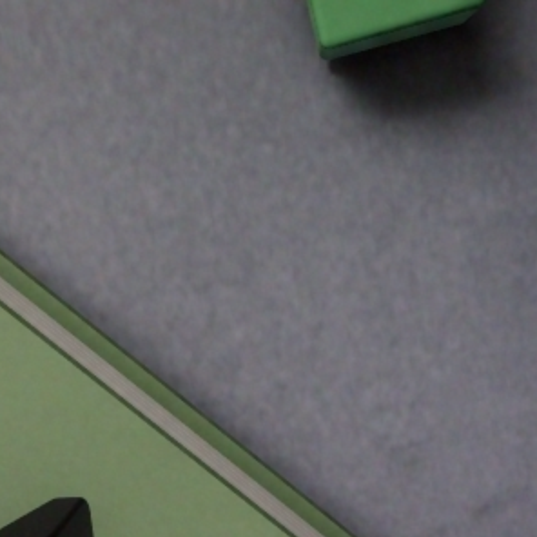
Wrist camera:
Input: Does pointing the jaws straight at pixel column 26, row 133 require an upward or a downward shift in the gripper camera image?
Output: up
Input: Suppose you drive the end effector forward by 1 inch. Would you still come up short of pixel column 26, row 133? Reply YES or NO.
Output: YES
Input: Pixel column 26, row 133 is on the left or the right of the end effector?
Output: left
